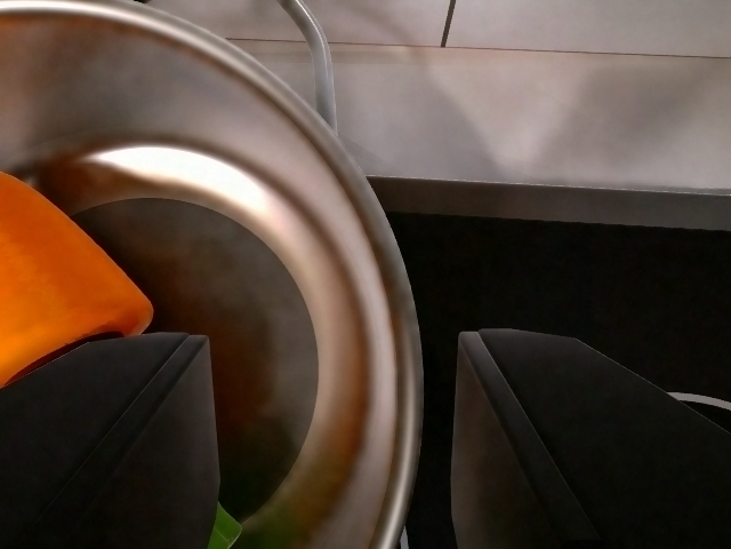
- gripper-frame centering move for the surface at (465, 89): right 2.8 centimetres / up 3.5 centimetres
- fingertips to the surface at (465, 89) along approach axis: 9.0 centimetres
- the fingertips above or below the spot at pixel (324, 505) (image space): above
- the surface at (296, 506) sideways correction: left 1.2 centimetres
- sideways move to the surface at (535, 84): right 4.6 centimetres
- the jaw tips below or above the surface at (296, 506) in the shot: above
